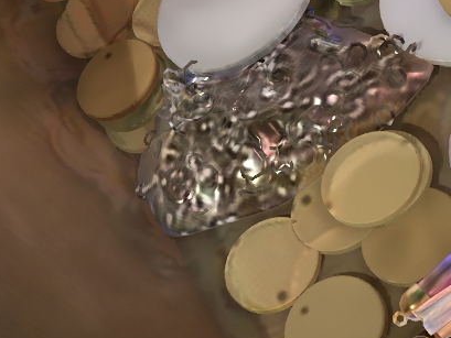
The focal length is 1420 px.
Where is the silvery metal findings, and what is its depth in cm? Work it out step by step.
Pixel: (309, 86)
Edge pixels: (266, 154), (380, 34)
Apparent size = √((380 - 266)² + (154 - 34)²) = 166 px
Actual size ≈ 4.5 cm
Distance from the camera = focal length · actual size / apparent size = 1420 · 4.5 / 166 = 38.5 cm
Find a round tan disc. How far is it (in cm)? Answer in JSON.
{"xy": [354, 326], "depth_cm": 34.3}
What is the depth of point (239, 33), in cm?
38.9
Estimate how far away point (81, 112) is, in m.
0.411
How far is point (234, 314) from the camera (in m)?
0.367
